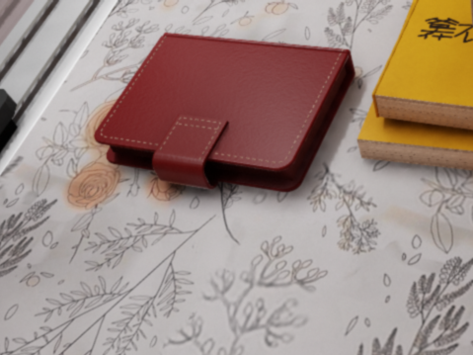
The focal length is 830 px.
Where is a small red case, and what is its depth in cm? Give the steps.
Location: (237, 135)
Edges: (113, 104), (330, 124)
Apparent size = √((330 − 113)² + (124 − 104)²) = 218 px
True size ≈ 10.8 cm
Depth = focal length × true size / apparent size = 830 × 10.8 / 218 = 41.1 cm
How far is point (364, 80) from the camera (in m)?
0.41
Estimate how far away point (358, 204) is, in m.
0.36
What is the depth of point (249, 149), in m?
0.37
